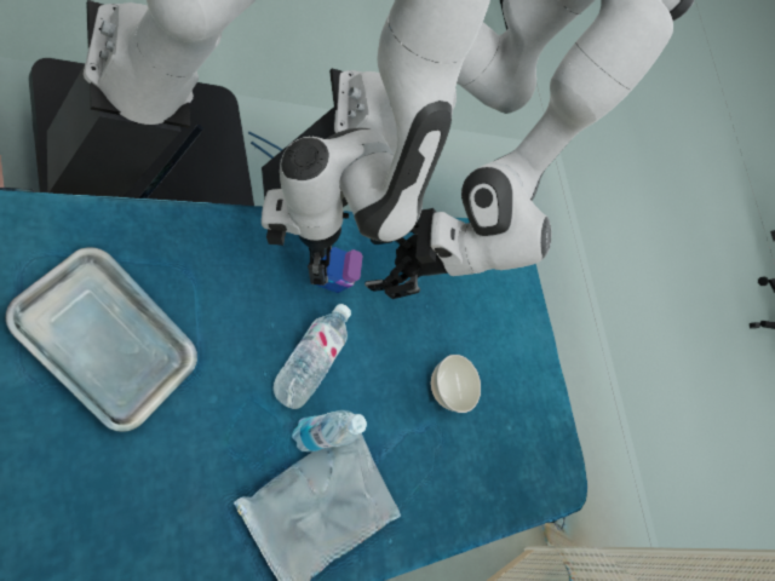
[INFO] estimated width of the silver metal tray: 0.26 m.
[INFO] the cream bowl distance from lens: 1.51 m.
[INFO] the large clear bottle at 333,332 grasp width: 0.07 m.
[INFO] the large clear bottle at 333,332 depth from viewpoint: 1.29 m.
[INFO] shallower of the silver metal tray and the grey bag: The silver metal tray.
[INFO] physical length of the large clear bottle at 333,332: 0.20 m.
